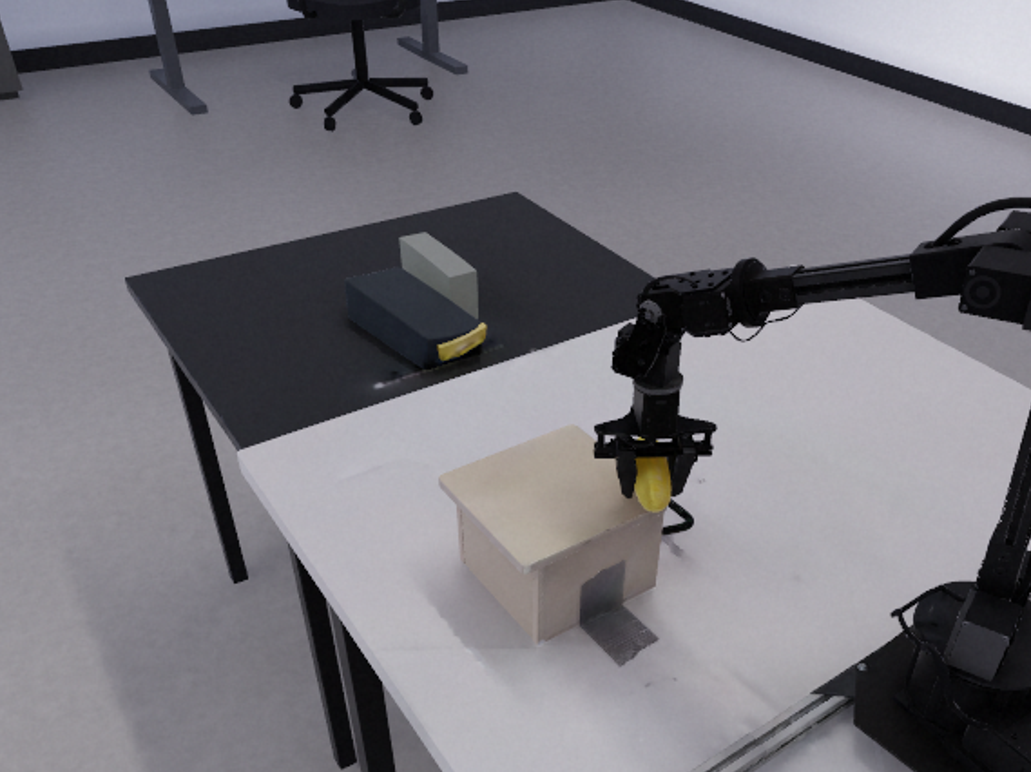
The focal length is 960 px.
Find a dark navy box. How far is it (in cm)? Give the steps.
Pixel: (381, 301)
Edge pixels: (392, 347), (431, 288)
Apparent size = sqrt((431 - 392)**2 + (347 - 288)**2) = 71 px
True size ~ 10.8 cm
Distance = focal length * true size / apparent size = 960 * 10.8 / 71 = 146.0 cm
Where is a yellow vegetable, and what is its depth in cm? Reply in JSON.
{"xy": [651, 499], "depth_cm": 79.3}
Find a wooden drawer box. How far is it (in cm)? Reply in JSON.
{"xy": [548, 521], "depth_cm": 83.0}
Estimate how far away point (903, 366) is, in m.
1.253
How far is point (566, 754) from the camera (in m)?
0.768
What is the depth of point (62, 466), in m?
2.226
